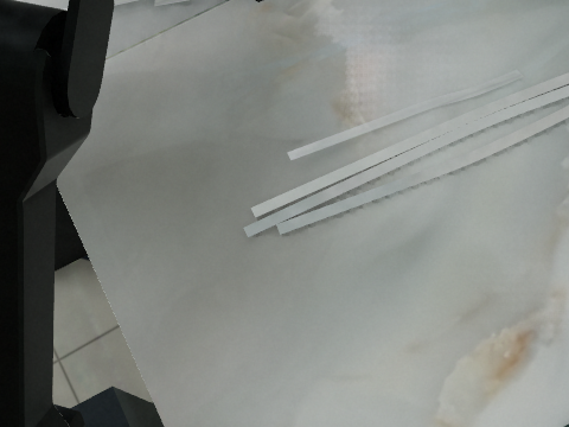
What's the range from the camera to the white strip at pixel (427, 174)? approximately 620 millimeters
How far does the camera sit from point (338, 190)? approximately 620 millimeters
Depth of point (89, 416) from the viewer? approximately 571 millimeters
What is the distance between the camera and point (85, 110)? approximately 332 millimeters
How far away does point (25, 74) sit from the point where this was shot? approximately 300 millimeters
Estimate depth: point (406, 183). approximately 619 millimeters
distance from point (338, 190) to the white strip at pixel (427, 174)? approximately 76 millimeters
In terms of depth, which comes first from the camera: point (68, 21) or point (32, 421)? point (68, 21)
